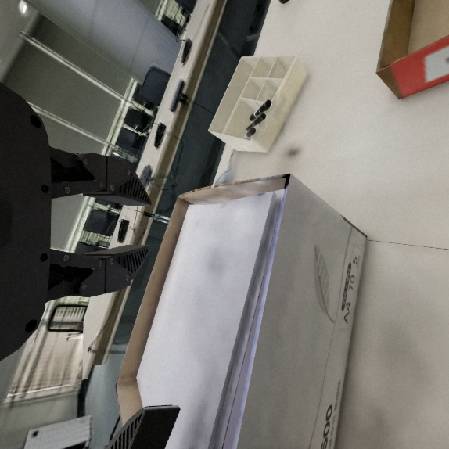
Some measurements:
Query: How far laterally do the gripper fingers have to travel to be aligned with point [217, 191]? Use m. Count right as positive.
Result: 0.084
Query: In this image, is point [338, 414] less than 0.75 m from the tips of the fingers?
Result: Yes.
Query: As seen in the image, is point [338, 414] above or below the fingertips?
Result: Below.
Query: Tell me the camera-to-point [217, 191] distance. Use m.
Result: 0.253
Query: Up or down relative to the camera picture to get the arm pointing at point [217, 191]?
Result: up
